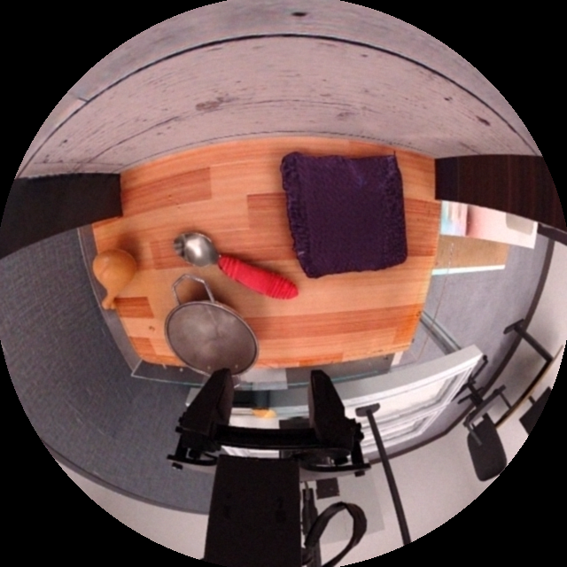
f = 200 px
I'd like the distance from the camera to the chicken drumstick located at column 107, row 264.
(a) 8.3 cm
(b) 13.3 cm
b

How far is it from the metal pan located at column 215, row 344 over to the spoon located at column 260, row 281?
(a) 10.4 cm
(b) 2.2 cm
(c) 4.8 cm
a

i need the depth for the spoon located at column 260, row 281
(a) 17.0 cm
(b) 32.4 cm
a

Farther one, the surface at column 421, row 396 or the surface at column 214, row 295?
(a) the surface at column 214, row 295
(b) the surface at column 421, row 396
b

